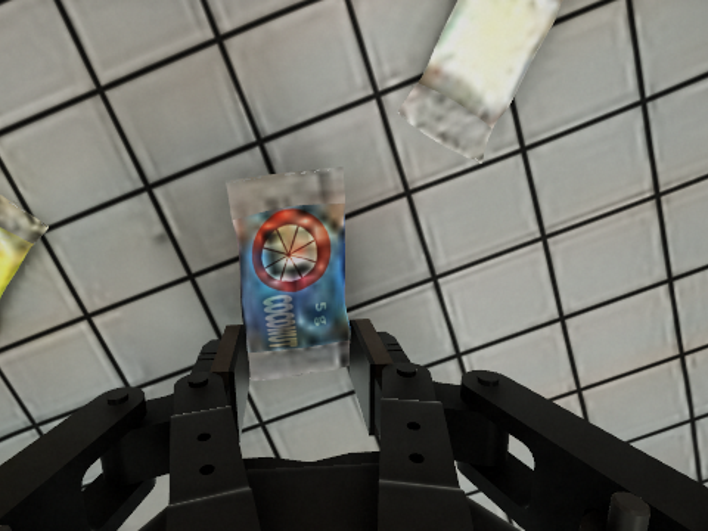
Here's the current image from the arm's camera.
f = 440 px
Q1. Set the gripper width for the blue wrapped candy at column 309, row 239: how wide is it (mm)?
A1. 35

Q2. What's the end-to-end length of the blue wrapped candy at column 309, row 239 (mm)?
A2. 71

